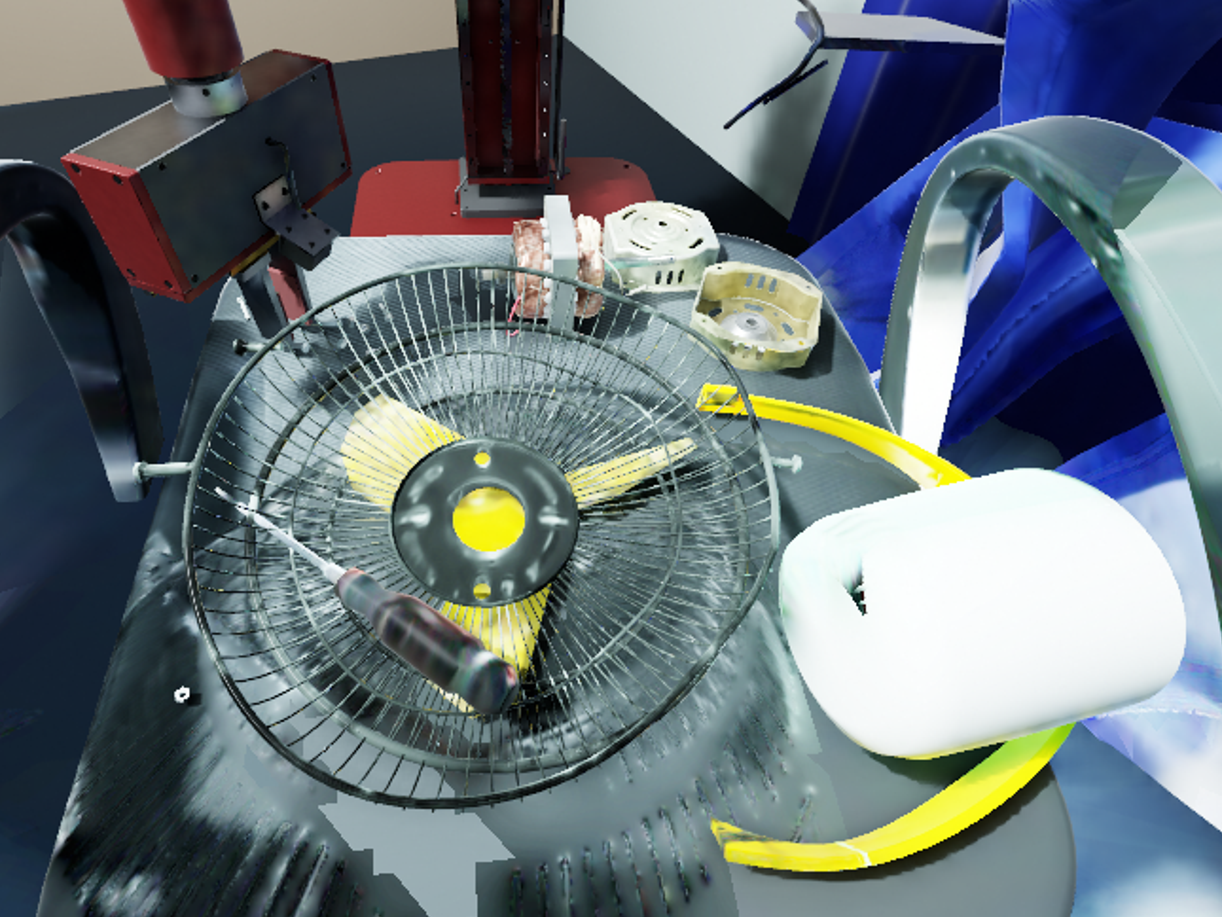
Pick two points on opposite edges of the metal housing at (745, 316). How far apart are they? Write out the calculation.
True size: about 9.2 cm
Endpoints: (693, 305), (818, 332)
Size in the image = sqrt((818 - 693)^2 + (332 - 305)^2) = 128 px
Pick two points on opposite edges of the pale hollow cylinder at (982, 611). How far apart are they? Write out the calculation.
True size: about 10.4 cm
Endpoints: (947, 485), (1017, 736)
Size in the image = sqrt((1017 - 947)^2 + (736 - 485)^2) = 261 px
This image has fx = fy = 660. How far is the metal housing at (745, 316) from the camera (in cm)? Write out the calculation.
Depth = focal length * true size / size in the image = 660 * 9.2 / 128 = 47.4 cm
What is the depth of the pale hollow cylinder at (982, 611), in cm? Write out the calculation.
Depth = focal length * true size / size in the image = 660 * 10.4 / 261 = 26.3 cm
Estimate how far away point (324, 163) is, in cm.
42.7
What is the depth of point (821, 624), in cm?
29.6
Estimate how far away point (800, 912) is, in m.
0.275
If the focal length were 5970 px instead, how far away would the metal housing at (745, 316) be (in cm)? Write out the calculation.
Depth = focal length * true size / size in the image = 5970 * 9.2 / 128 = 429.1 cm
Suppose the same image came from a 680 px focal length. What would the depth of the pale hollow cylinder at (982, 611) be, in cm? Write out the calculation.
Depth = focal length * true size / size in the image = 680 * 10.4 / 261 = 27.1 cm
